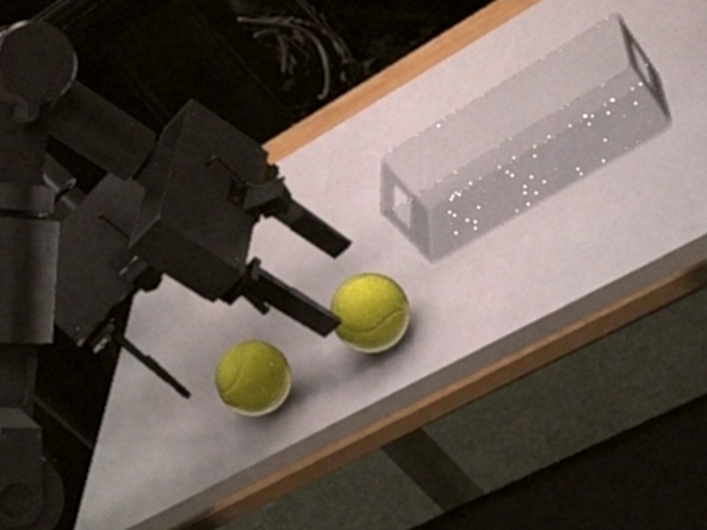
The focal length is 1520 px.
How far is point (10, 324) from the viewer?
1.118 metres

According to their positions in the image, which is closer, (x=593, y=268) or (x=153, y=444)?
(x=593, y=268)

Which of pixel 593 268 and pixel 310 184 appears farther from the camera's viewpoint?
pixel 310 184

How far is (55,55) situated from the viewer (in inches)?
43.61

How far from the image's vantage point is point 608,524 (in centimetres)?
126.9

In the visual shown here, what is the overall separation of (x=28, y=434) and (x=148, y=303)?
2.164ft

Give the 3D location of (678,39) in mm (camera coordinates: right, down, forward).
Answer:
(291, -202, 1362)

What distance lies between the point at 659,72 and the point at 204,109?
1.321 ft

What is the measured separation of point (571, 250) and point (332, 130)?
0.504 metres

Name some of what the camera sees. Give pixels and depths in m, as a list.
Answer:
- clear plastic bin [462, 152]: 1.393 m

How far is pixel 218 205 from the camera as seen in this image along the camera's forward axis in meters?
1.222

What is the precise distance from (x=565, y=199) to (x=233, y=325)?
15.43 inches

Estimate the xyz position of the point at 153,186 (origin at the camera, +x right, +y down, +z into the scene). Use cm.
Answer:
(-16.1, -6.3, 122.3)

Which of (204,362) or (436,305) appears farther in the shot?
(204,362)

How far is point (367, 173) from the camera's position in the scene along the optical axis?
1563 millimetres

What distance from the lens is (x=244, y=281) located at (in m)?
1.208

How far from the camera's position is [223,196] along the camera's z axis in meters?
1.234

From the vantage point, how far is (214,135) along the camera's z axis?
50.23 inches
